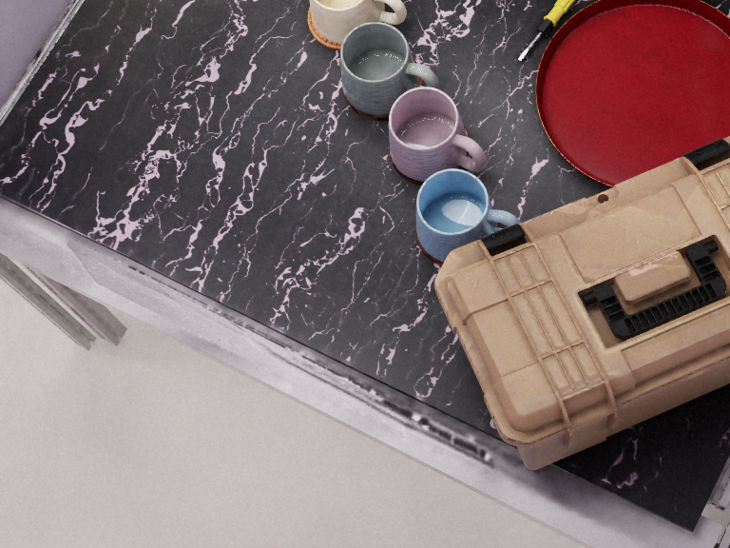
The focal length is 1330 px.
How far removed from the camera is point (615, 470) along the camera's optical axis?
163.4 cm

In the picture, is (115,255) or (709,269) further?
(115,255)

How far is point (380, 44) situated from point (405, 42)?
0.260 feet

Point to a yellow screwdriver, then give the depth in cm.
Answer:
(555, 13), 183.7 cm

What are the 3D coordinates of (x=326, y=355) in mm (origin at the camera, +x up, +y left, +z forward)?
(-106, 50, 1736)

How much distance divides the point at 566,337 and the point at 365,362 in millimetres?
340

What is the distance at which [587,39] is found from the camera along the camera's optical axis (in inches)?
72.09

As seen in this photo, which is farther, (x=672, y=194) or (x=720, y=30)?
(x=720, y=30)

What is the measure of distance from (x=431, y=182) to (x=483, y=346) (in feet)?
0.971

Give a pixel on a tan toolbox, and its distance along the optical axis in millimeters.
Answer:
(644, 266), 1484 millimeters

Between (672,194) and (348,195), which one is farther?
(348,195)

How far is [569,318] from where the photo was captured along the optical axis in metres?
1.474

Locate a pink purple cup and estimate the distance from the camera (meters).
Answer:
(417, 139), 1.797 meters

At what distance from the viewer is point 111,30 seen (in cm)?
194.0

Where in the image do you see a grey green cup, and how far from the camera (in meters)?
(372,45), 1.833 meters

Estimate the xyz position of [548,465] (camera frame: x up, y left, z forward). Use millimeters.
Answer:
(-239, -230, 1666)

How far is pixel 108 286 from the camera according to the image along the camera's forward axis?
1.826 metres

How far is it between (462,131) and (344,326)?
297 mm

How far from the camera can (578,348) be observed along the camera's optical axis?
146.0cm

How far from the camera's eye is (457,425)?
169.8 cm

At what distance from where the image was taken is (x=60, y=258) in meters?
1.850
